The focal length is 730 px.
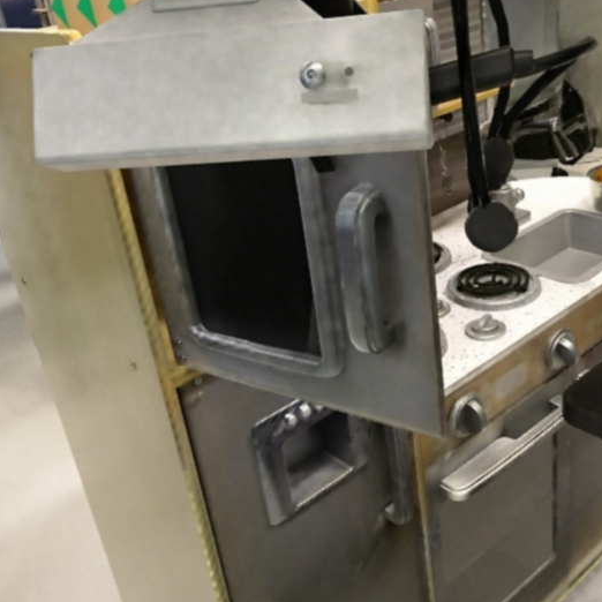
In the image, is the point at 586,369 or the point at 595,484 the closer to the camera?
the point at 586,369

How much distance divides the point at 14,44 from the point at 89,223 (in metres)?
0.15

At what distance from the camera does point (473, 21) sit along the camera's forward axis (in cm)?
122.9

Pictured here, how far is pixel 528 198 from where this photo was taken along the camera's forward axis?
4.432 ft

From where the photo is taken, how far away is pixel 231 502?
0.70 metres

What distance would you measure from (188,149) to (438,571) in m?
0.86

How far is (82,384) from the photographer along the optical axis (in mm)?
824

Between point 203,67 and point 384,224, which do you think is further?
point 384,224

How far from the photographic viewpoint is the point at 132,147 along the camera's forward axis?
0.24 m

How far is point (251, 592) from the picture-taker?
2.475 ft

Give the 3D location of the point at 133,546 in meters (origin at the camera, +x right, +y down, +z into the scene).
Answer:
(-0.206, 0.301, 0.931)

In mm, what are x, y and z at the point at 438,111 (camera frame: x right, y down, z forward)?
(200, -276, 1047)

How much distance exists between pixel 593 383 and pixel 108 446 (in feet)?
1.71

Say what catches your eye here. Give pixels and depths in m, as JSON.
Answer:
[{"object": "oven knob", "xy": [465, 416], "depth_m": 0.881}]

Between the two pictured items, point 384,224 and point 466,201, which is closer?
point 384,224

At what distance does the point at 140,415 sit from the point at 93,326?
0.09 meters

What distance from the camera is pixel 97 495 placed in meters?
0.99

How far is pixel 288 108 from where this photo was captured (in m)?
0.22
